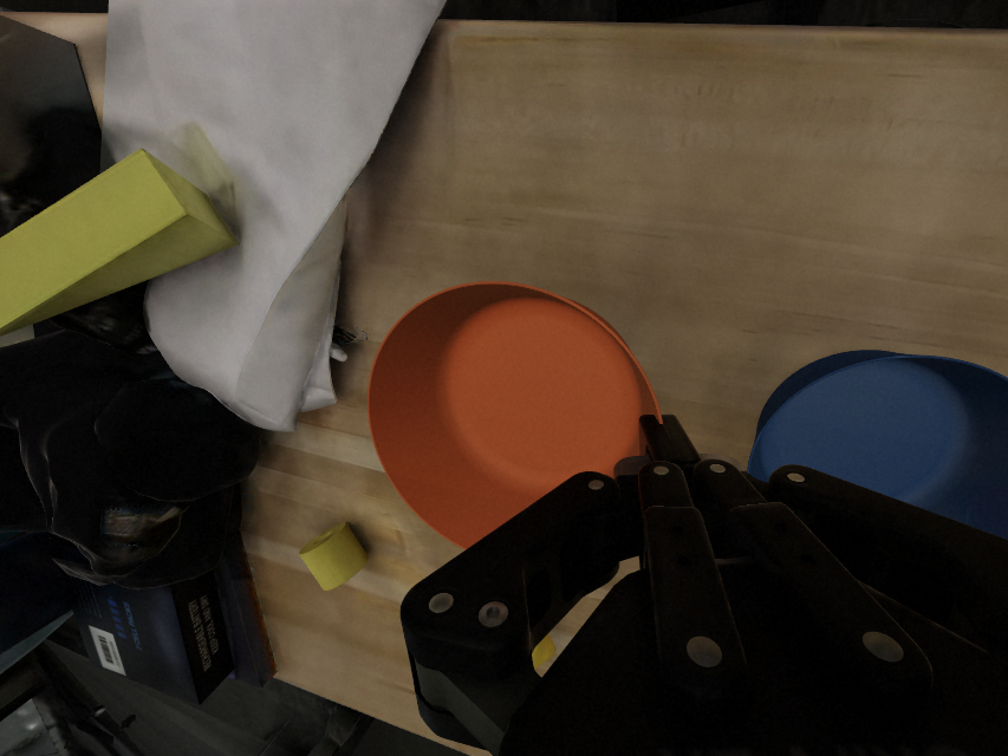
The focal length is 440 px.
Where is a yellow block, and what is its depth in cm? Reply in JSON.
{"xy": [108, 222], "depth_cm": 22.8}
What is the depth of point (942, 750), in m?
0.056
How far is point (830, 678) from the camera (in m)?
0.065
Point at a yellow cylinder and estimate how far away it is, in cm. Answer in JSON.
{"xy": [331, 568], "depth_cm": 33.7}
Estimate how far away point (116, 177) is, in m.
0.223
